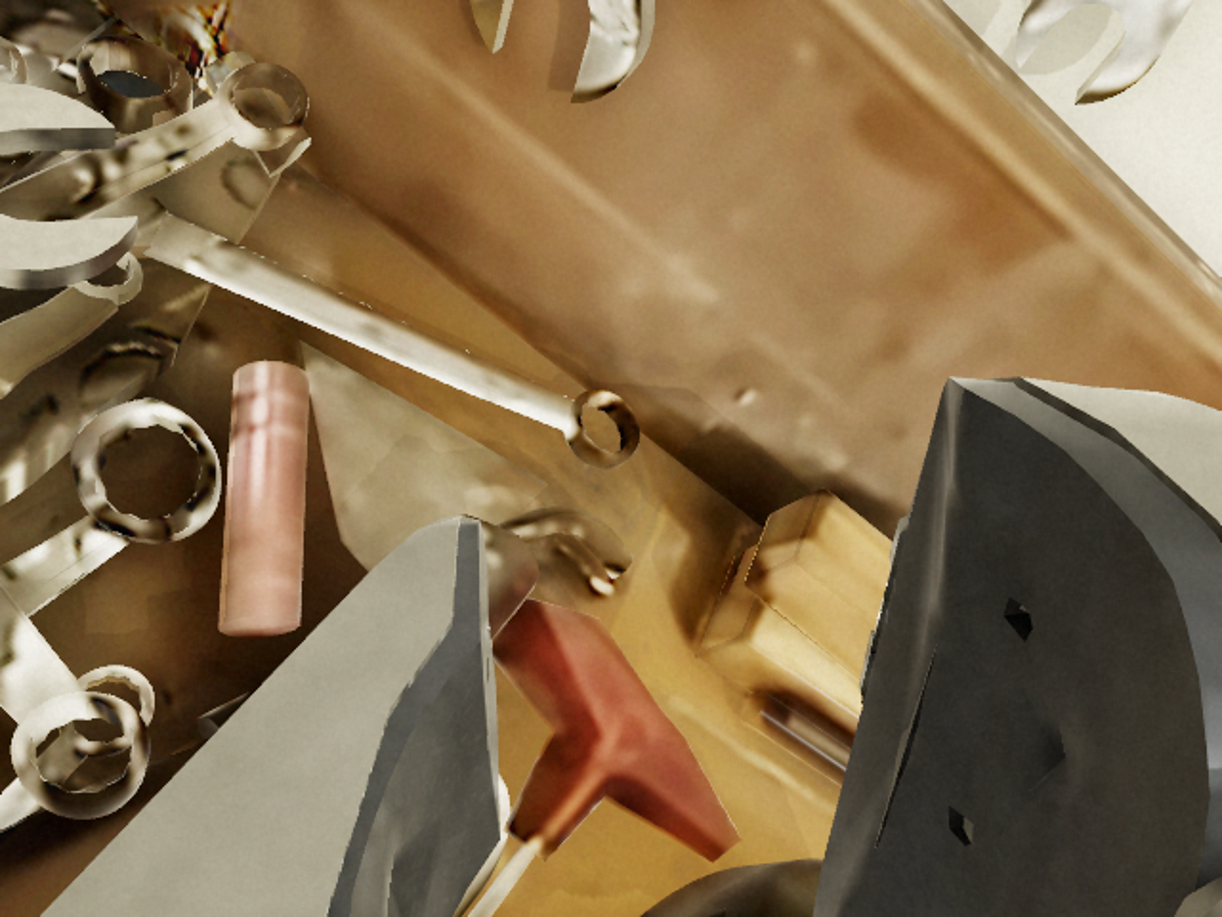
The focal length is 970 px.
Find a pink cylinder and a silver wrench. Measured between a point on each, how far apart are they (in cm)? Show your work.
Pink cylinder: at (275, 505), depth ≈ 22.8 cm
Silver wrench: at (161, 234), depth ≈ 25.2 cm
Difference in the image plane ≈ 7.9 cm
Depth difference = 25.2 − 22.8 = 2.4 cm
Total distance = √(difference in the image plane² + depth difference²) = √(7.9² + 2.4²) = 8.3 cm
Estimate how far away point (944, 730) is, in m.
0.06
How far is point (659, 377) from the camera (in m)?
0.32
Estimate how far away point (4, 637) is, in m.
0.19
